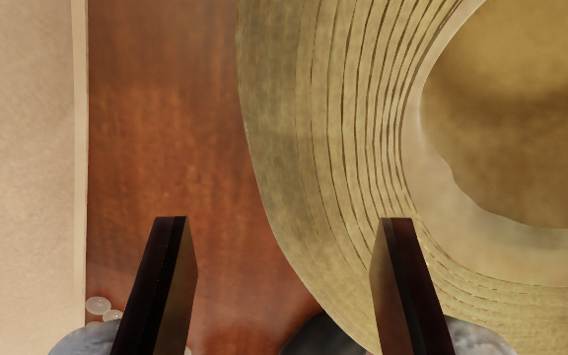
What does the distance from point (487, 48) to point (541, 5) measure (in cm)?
3.1

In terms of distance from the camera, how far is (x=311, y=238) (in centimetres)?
14.3

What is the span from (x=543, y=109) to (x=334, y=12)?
0.202m

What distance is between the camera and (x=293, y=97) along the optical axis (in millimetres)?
125

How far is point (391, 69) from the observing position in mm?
134

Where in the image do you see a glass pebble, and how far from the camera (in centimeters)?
(99, 309), 36.5 centimeters

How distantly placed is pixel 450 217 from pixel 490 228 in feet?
0.087

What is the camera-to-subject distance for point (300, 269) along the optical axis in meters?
0.158

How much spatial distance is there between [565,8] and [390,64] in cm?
16.0

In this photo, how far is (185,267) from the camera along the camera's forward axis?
98 mm

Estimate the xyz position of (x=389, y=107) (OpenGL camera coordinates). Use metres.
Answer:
(0.033, 0.022, -0.143)

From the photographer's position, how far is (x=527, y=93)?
262 millimetres

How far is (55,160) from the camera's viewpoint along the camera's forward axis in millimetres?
282

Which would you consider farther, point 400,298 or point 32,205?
point 32,205

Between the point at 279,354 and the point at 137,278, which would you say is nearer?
the point at 137,278

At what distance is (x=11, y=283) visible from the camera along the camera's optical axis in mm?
354

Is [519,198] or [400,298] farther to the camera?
[519,198]

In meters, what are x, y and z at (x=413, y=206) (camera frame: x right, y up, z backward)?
(0.049, -0.011, -0.171)
